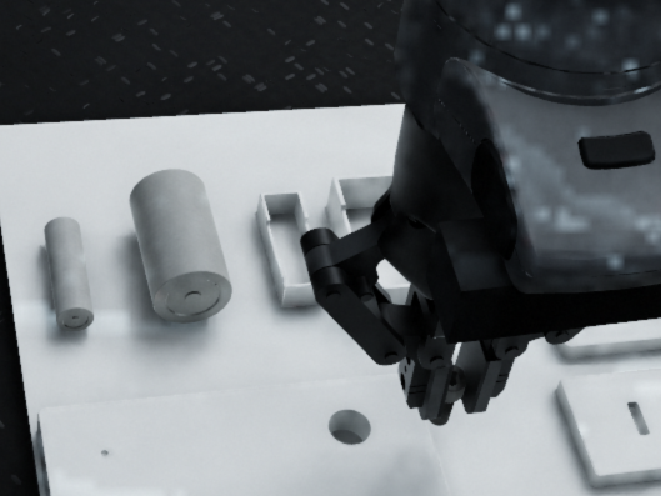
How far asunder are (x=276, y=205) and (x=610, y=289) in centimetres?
31.5

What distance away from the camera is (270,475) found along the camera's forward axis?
2.240ft

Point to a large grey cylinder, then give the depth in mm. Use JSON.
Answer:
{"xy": [179, 266], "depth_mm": 722}

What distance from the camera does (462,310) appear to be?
499 millimetres

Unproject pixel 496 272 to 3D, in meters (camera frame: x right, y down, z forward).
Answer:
(0.046, 0.007, 0.497)

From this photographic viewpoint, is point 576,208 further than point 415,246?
No

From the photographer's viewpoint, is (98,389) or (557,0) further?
(98,389)

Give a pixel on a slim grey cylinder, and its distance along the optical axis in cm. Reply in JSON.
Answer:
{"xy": [68, 287], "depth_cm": 72.8}

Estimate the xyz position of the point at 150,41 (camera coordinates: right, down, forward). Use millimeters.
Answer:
(-87, -99, 865)

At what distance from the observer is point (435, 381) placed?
652mm

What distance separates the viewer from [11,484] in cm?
68.9

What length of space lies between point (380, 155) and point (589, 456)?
0.186 m

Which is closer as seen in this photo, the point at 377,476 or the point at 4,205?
the point at 377,476

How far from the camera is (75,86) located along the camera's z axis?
32.96 inches

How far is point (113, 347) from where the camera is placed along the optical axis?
2.395ft

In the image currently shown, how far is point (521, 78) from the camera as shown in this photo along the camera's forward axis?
19.28 inches

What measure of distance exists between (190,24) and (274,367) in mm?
218

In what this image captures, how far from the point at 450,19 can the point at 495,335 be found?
0.301 feet

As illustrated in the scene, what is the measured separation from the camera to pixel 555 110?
491mm
